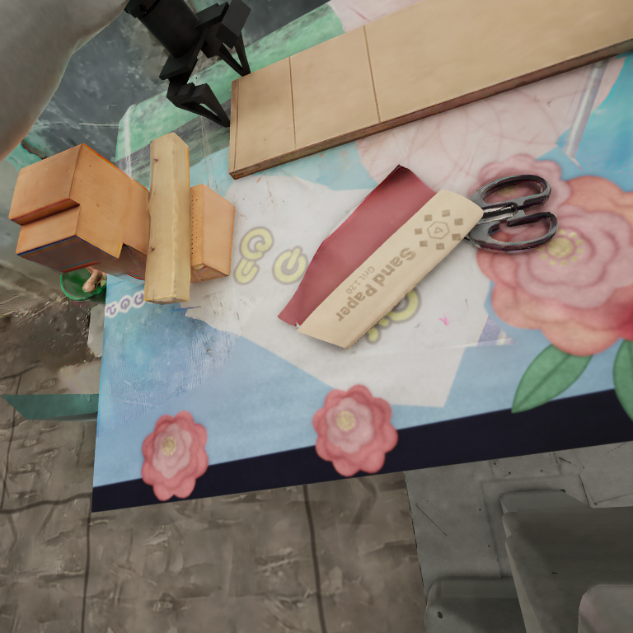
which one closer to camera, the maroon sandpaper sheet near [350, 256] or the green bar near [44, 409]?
maroon sandpaper sheet

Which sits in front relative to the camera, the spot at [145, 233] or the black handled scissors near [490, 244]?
black handled scissors near [490, 244]

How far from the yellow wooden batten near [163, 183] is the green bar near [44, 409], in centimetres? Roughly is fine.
130

